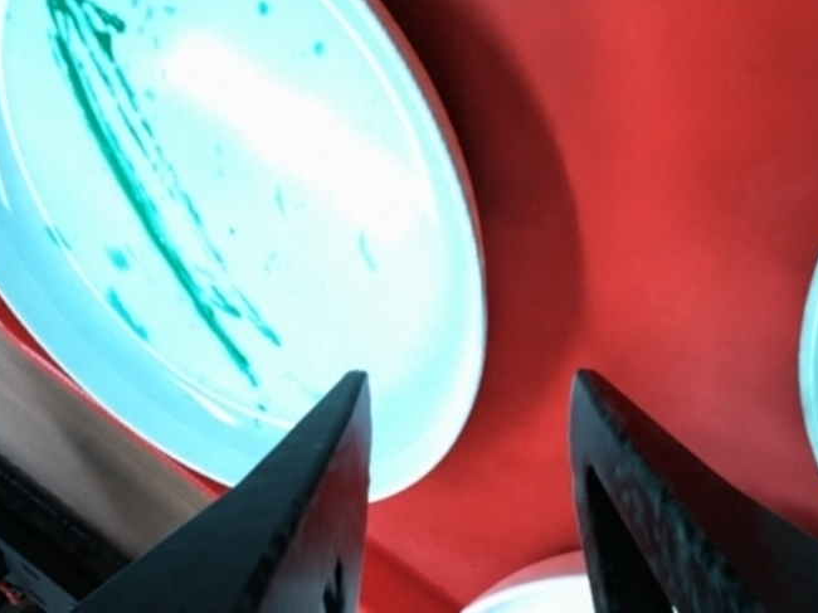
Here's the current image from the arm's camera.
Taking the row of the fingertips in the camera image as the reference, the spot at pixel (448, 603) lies below it.
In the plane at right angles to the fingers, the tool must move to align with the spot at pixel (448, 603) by 0.001m left and 0.152m down.
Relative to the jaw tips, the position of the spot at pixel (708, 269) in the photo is higher.
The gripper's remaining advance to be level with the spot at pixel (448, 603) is 0.052m.
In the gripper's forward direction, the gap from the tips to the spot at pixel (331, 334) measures 0.060m.
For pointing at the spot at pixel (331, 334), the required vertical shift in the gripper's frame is down.
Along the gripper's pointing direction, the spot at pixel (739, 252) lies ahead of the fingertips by 0.027m.
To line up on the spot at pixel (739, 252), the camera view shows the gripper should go up.
